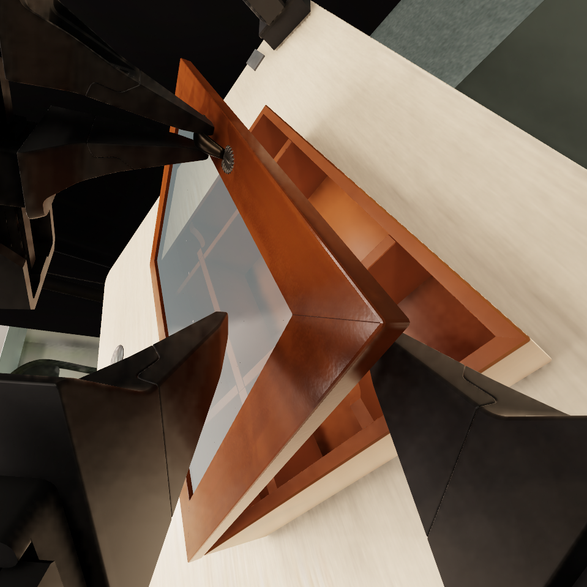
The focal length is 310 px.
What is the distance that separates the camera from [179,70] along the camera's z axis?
223mm

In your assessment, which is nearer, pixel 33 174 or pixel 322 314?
pixel 322 314

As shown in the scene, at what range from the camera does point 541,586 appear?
4.8cm

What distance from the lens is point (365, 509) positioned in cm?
17.4

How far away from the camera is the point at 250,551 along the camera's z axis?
21.4 centimetres

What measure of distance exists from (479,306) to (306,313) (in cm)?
7.3

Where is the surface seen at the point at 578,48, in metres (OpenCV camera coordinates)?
(0.258, -0.226, 0.311)

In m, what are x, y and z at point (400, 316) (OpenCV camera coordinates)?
(0.020, 0.004, 0.064)

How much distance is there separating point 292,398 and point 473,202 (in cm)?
15.7

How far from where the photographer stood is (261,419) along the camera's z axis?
0.100m

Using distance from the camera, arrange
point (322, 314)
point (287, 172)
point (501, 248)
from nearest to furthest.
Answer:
point (322, 314) < point (501, 248) < point (287, 172)

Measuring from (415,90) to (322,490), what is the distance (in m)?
0.261

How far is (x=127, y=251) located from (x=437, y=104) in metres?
0.573

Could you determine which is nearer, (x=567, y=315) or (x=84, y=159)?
(x=84, y=159)

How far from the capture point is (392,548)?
0.161 meters

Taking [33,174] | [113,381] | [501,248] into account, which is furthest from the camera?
[501,248]

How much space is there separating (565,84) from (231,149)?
1.157 ft

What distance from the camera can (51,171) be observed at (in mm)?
112

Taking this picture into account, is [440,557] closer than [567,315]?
Yes

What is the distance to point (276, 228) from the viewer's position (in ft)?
0.311

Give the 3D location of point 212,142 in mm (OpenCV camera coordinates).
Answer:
(-37, -66, 135)

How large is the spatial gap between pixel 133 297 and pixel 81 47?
1.492 feet

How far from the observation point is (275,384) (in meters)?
0.093
